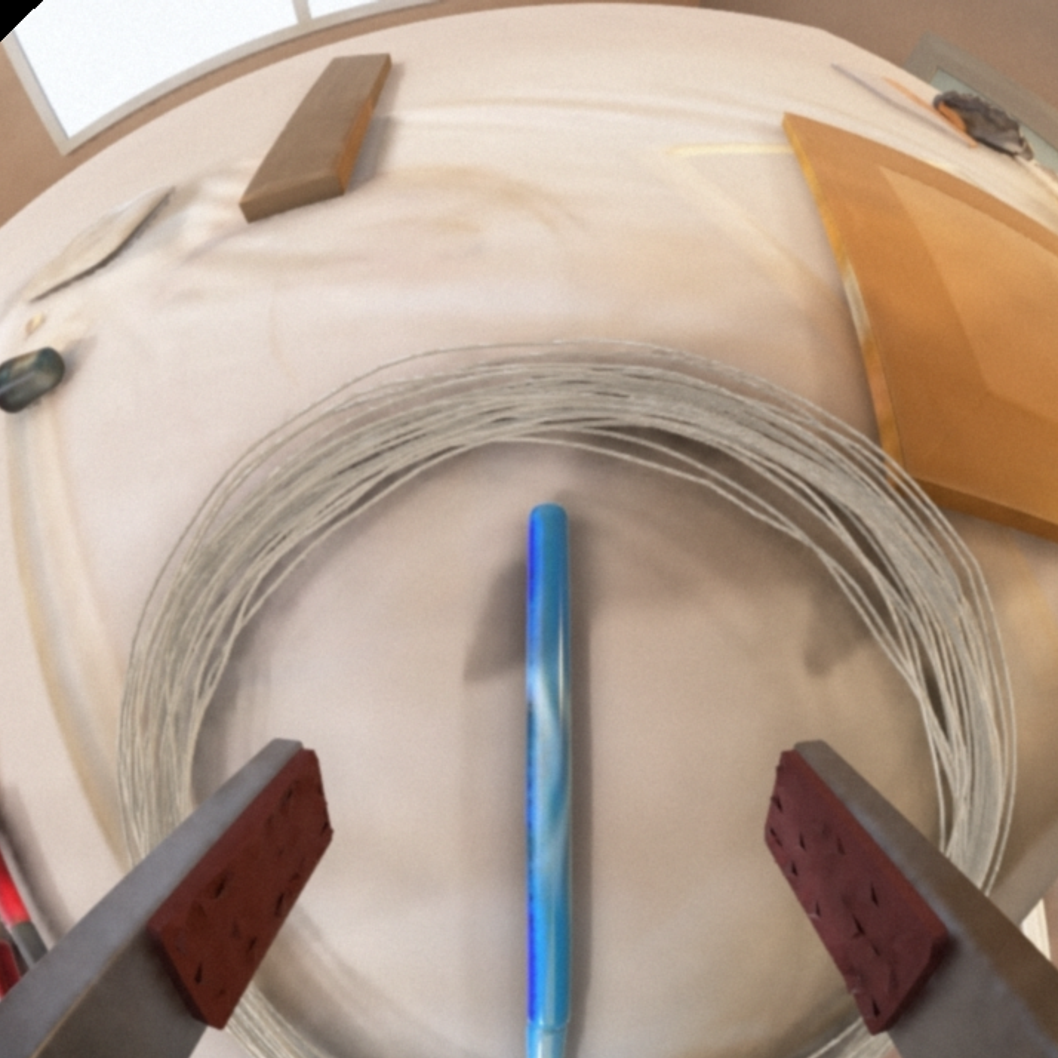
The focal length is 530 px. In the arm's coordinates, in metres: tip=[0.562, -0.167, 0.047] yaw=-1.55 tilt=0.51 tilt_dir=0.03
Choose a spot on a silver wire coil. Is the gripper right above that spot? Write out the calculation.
Silver wire coil: pixel (877, 511)
Where the gripper would land: (549, 796)
Offset right in the image ≈ 0.077 m
Offset up in the image ≈ 0.057 m
Image right, in the arm's axes = (cos(yaw), sin(yaw)) = (cos(-1.55), sin(-1.55)) = (0.021, -1.000)
Image up, in the arm's axes = (-sin(yaw), cos(yaw)) = (1.000, 0.021)
Move = offset right × image right + offset up × image up = 0.077 × (0.021, -1.000) + 0.057 × (1.000, 0.021) = (0.059, -0.076) m
Goal = tip + move = (0.562, -0.167) + (0.059, -0.076) = (0.621, -0.243) m
Distance to move = √(0.059² + (-0.076)²) = 0.096 m
Lined up (within 0.02 m)? 0.096 ≥ 0.02, so no
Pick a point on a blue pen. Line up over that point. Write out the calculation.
Blue pen: pixel (549, 569)
Where the gripper would land: (549, 796)
Offset right in the image ≈ 0.000 m
Offset up in the image ≈ 0.045 m
Image right, in the arm's axes = (cos(yaw), sin(yaw)) = (cos(-1.55), sin(-1.55)) = (0.021, -1.000)
Image up, in the arm's axes = (-sin(yaw), cos(yaw)) = (1.000, 0.021)
Move = offset right × image right + offset up × image up = 0.000 × (0.021, -1.000) + 0.045 × (1.000, 0.021) = (0.045, 0.001) m
Goal = tip + move = (0.562, -0.167) + (0.045, 0.001) = (0.607, -0.166) m
Distance to move = √(0.045² + 0.001²) = 0.045 m
Already lined up (within 0.02 m)? 0.045 ≥ 0.02, so no
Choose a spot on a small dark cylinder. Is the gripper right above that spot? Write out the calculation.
Small dark cylinder: pixel (11, 378)
Where the gripper would land: (549, 796)
Offset right in the image ≈ -0.230 m
Offset up in the image ≈ 0.128 m
Image right, in the arm's axes = (cos(yaw), sin(yaw)) = (cos(-1.55), sin(-1.55)) = (0.021, -1.000)
Image up, in the arm's axes = (-sin(yaw), cos(yaw)) = (1.000, 0.021)
Move = offset right × image right + offset up × image up = -0.230 × (0.021, -1.000) + 0.128 × (1.000, 0.021) = (0.123, 0.233) m
Goal = tip + move = (0.562, -0.167) + (0.123, 0.233) = (0.685, 0.066) m
Distance to move = √(0.123² + 0.233²) = 0.263 m
Lined up (within 0.02 m)? 0.263 ≥ 0.02, so no
